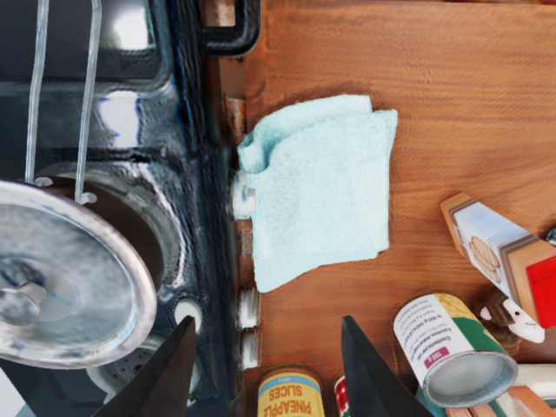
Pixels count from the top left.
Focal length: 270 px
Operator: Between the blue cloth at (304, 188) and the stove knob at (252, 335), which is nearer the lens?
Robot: the blue cloth
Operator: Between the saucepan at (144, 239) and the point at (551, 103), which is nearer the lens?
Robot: the saucepan at (144, 239)
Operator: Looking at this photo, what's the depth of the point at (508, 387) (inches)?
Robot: ~7.7 inches
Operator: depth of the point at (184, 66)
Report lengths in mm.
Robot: ~112 millimeters
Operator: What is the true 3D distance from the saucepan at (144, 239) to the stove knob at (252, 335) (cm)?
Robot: ~14.2 centimeters
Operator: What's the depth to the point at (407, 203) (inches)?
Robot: ~7.5 inches
